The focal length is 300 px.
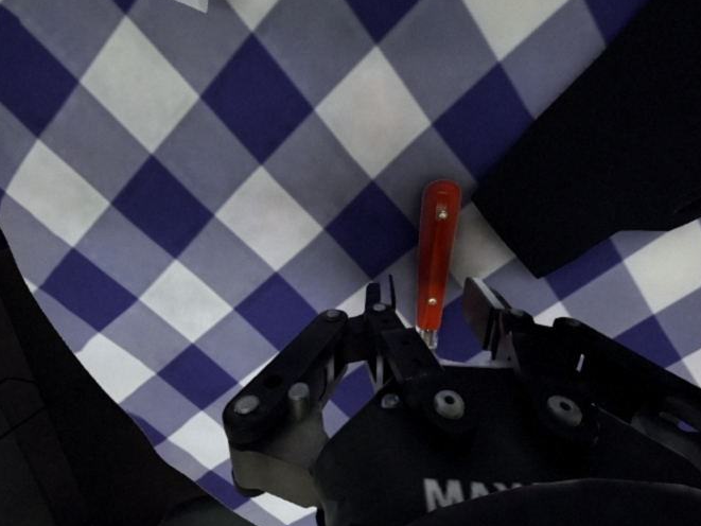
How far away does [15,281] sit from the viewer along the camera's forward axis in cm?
110.0

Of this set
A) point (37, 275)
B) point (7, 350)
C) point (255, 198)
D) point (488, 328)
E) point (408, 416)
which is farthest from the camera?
point (7, 350)

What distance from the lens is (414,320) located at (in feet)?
0.626

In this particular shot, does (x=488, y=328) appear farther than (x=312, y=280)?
No

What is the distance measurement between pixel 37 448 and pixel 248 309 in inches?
66.91

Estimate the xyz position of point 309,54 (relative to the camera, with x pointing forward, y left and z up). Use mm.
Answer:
(148, 19, 100)

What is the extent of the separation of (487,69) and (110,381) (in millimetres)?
308

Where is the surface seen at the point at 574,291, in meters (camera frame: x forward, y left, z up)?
(0.174, -0.136, -0.017)

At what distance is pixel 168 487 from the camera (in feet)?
4.564

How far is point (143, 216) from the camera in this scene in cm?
18.4

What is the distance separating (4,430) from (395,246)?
1.713 metres

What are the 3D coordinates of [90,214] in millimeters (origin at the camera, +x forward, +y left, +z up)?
(187, 149, 28)

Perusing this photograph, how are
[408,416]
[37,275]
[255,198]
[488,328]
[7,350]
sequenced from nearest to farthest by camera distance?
[408,416] → [488,328] → [255,198] → [37,275] → [7,350]

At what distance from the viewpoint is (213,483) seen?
0.842 ft

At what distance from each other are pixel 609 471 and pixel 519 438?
0.057 ft

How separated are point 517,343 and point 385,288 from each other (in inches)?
2.50

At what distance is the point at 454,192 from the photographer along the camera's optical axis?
148mm

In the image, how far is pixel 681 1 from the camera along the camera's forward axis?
0.117 meters

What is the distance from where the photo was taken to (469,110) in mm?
148

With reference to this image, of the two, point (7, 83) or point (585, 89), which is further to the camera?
point (7, 83)

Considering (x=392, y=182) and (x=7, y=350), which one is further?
(x=7, y=350)

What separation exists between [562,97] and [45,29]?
9.83 inches

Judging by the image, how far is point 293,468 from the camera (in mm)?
69
